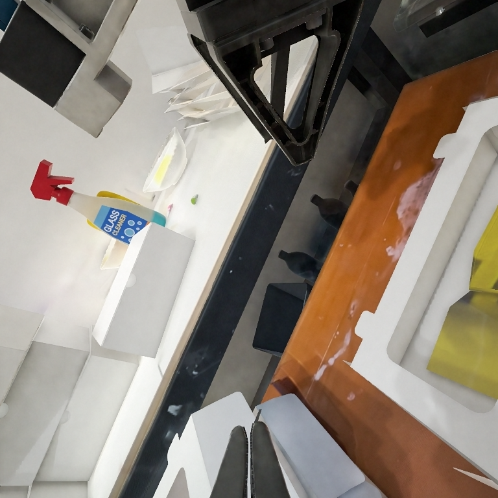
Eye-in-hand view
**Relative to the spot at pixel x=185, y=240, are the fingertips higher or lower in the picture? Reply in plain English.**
In the picture, the fingertips appear lower than the spot at pixel x=185, y=240.

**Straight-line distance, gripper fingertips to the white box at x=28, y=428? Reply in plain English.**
The white box at x=28, y=428 is 15.2 inches away.

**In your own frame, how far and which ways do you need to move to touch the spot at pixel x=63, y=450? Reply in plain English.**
9.2 inches left, 10.7 inches down and 7.2 inches forward in the hand's frame.

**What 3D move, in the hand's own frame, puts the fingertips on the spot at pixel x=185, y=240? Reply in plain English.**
Measured from the fingertips in the tool frame, the spot at pixel x=185, y=240 lies 3.6 inches left, 1.4 inches down and 12.1 inches forward.

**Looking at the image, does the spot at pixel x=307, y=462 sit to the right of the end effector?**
yes

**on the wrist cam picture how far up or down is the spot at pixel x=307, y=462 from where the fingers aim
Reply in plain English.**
Should be 6.8 inches down.

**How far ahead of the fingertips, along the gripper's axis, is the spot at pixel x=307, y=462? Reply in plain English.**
4.2 inches or so.

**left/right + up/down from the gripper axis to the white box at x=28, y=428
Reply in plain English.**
To line the gripper up with the white box at x=28, y=428 in its own frame, it should move 10.3 inches left and 8.8 inches down.

